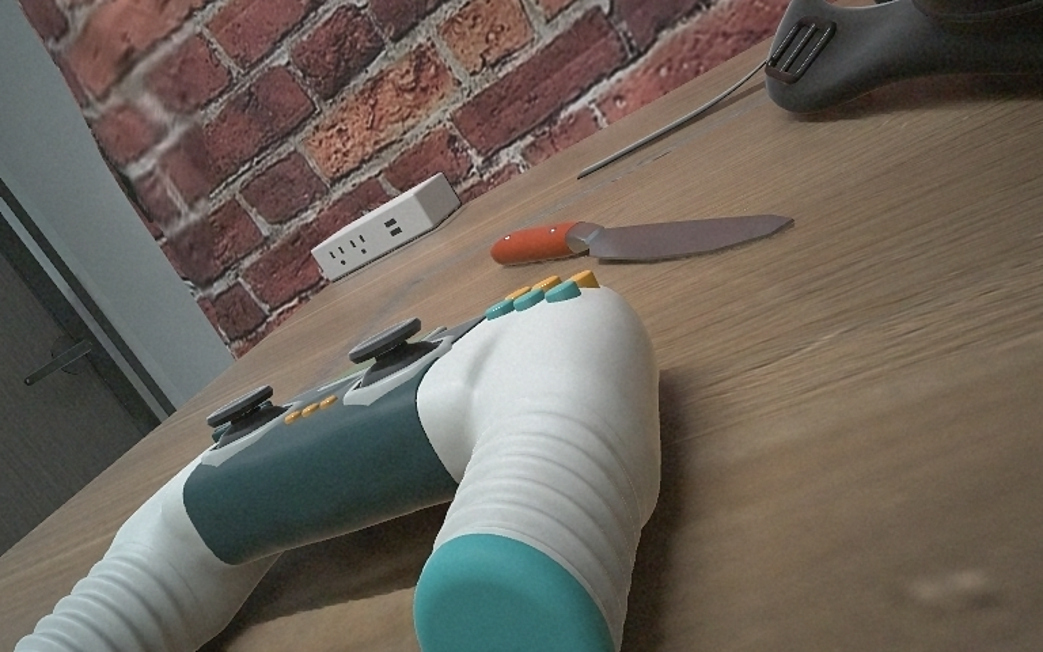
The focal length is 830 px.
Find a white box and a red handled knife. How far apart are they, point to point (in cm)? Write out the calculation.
White box: pixel (374, 230), depth ≈ 81.0 cm
Red handled knife: pixel (591, 234), depth ≈ 36.2 cm
Offset across the image ≈ 18.2 cm
Depth offset = 81.0 − 36.2 = 44.8 cm
Straight-line distance = √(offset across the image² + depth offset²) = √(18.2² + 44.8²) = 48.4 cm
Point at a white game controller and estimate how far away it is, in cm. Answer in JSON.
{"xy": [478, 410], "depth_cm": 15.4}
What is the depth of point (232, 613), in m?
0.212
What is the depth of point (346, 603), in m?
0.193
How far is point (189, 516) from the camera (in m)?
0.198
